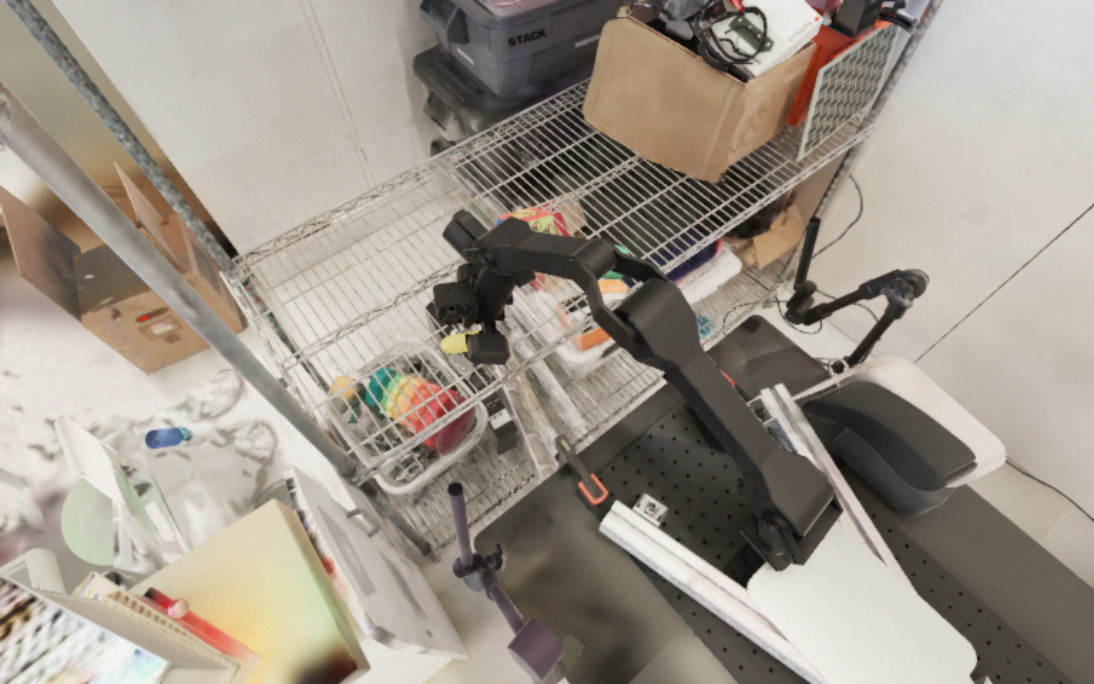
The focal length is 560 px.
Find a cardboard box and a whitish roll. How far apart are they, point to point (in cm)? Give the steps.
Cardboard box: at (650, 107), depth ~ 115.6 cm
Whitish roll: at (574, 422), depth ~ 147.3 cm
Offset in the image plane ~ 71.2 cm
Depth offset = 147.3 - 115.6 = 31.7 cm
Straight-line distance = sqrt(offset in the image plane**2 + depth offset**2) = sqrt(71.2**2 + 31.7**2) = 77.9 cm
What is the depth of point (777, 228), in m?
1.699
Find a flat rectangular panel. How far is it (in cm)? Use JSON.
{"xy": [846, 90], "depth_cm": 117.5}
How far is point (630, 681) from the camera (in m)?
0.680
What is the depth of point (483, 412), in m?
1.402
